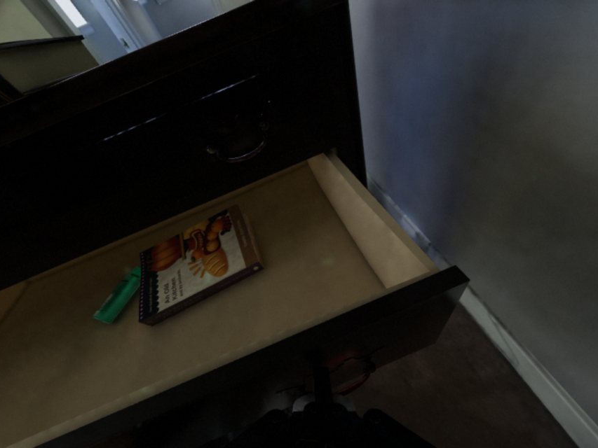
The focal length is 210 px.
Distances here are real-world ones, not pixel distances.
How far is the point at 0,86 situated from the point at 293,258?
313 millimetres

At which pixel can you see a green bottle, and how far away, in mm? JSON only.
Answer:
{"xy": [130, 281], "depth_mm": 410}

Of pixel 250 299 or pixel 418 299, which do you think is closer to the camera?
pixel 418 299

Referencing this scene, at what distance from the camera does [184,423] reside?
162mm

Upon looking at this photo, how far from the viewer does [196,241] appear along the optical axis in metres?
0.390

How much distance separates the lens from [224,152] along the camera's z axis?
0.804 feet

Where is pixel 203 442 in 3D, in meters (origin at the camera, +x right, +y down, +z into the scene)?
(-0.099, 0.233, 0.234)

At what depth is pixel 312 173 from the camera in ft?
1.641

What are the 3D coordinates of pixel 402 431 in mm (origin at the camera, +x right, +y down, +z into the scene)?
(50, 98, 99)

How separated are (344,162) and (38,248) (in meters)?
0.388

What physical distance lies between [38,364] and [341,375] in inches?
20.12

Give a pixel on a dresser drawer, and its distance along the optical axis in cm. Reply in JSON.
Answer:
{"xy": [113, 191], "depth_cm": 24.6}

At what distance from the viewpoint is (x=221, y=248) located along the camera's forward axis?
1.210ft

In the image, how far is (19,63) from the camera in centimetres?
16.8

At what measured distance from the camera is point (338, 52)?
0.684 ft

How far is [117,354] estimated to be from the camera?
0.340m

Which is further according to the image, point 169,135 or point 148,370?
point 148,370

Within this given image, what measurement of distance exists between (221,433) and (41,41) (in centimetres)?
39.5

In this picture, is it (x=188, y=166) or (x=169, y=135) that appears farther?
(x=188, y=166)

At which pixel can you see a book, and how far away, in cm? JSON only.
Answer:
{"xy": [200, 271], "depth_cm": 35.6}
